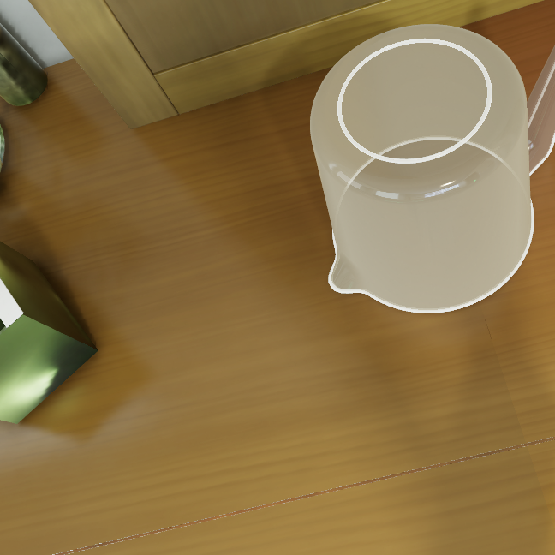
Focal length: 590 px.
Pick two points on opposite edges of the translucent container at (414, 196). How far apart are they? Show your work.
True size ≈ 16.0 cm
Opposite edges: (385, 303), (462, 28)
Size in the image = √((462 - 385)² + (303 - 28)²) = 286 px
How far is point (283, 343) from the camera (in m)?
0.376
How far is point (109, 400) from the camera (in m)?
0.386
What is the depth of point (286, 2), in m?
0.406
